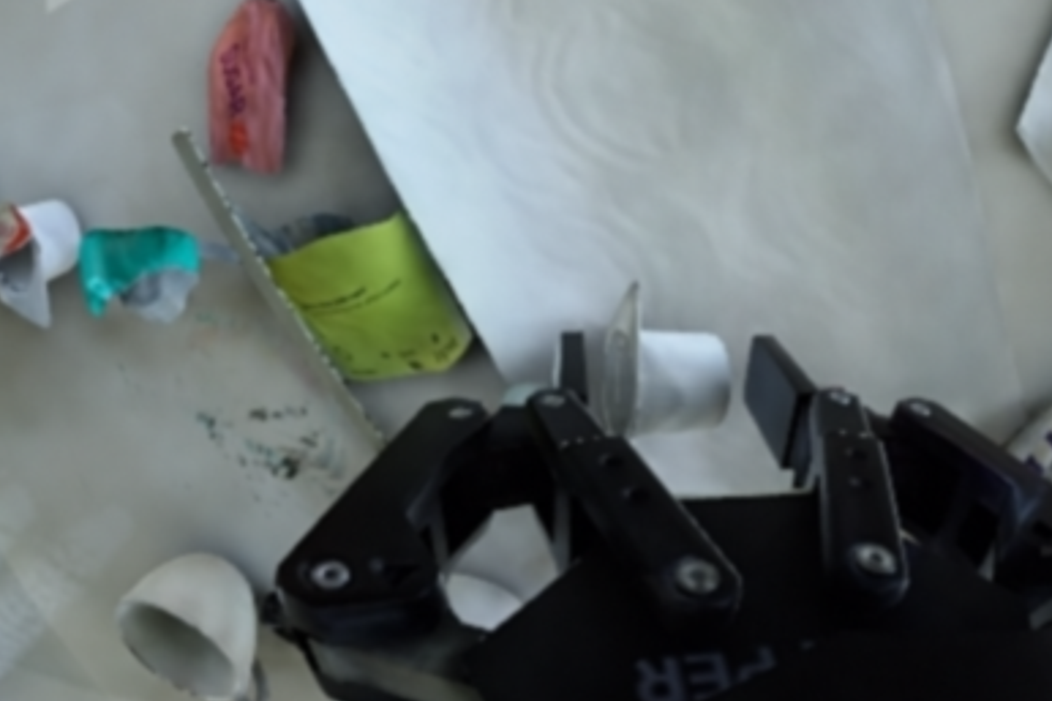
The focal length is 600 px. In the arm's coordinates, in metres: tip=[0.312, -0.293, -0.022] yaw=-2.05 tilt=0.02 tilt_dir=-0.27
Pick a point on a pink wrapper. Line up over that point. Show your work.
Pink wrapper: pixel (243, 115)
Spot straight below the gripper: (658, 346)
Error right in the picture ~ -0.128 m
Error up in the picture ~ 0.071 m
Picture right, in the arm's axes = (cos(yaw), sin(yaw)) = (cos(-2.05), sin(-2.05)) = (-0.461, -0.887)
Picture up, in the arm's axes = (-sin(yaw), cos(yaw)) = (0.887, -0.461)
Move = error right * picture right + error up * picture up = -0.128 * (-0.461, -0.887) + 0.071 * (0.887, -0.461) = (0.122, 0.081) m
Goal = tip + move = (0.312, -0.293) + (0.122, 0.081) = (0.434, -0.212) m
Distance to move = sqrt(0.122**2 + 0.081**2) = 0.146 m
Lined up before moving (within 0.02 m)? 0.146 >= 0.02, so no
